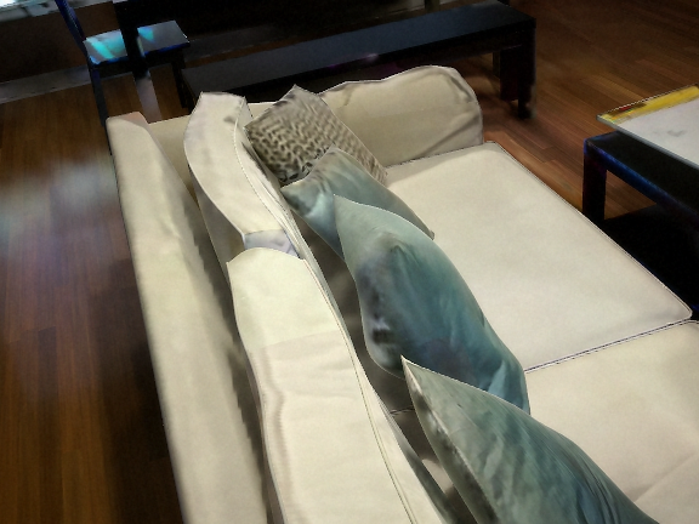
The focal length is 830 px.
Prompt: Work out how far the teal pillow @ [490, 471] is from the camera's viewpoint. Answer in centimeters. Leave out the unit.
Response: 107

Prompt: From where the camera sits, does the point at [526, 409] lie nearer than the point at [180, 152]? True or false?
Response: True

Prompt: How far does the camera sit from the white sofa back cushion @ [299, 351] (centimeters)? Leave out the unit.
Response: 112

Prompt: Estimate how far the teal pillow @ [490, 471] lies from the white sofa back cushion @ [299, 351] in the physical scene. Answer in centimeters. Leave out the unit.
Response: 29

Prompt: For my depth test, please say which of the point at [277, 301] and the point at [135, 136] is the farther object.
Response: point at [135, 136]

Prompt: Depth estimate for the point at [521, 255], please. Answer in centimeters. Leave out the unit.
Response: 189

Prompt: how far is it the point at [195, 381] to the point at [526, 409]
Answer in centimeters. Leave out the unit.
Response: 58

